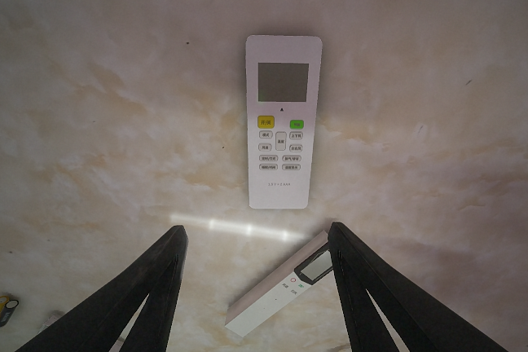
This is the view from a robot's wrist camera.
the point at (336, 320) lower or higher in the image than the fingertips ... lower
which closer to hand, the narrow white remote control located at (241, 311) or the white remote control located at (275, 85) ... the white remote control
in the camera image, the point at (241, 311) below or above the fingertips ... below
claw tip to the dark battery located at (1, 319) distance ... 350 mm
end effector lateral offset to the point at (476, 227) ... right by 228 mm
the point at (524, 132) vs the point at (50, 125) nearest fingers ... the point at (50, 125)
